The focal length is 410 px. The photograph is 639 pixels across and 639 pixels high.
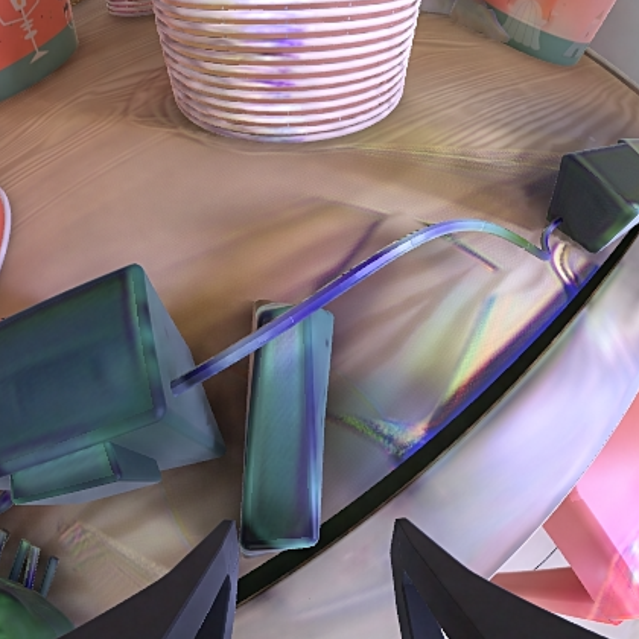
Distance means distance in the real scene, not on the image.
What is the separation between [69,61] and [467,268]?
39.1 cm

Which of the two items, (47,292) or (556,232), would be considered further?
(556,232)

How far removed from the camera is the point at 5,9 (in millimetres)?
185

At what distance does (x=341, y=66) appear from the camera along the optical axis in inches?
6.99

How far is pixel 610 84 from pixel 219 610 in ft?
1.70

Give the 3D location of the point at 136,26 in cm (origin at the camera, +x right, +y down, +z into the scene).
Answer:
(-18.2, -29.6, 30.4)

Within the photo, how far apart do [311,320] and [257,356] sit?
2.3 cm

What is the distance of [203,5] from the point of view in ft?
0.48

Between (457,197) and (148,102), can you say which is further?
(148,102)

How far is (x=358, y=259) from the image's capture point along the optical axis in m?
0.19

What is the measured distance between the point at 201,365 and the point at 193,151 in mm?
166

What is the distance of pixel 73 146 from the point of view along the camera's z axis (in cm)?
22.1

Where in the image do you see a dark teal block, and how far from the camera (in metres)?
(276,379), 0.133 metres

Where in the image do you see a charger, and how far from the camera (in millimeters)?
[23, 413], 86 millimeters

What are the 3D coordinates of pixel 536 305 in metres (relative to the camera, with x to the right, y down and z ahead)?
(0.107, -0.007, 0.181)

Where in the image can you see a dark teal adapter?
(183, 382)

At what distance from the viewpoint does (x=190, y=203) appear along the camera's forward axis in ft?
0.65

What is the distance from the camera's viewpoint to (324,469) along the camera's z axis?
14.6cm

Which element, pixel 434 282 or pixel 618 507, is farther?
pixel 618 507

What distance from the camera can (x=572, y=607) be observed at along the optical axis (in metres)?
0.36
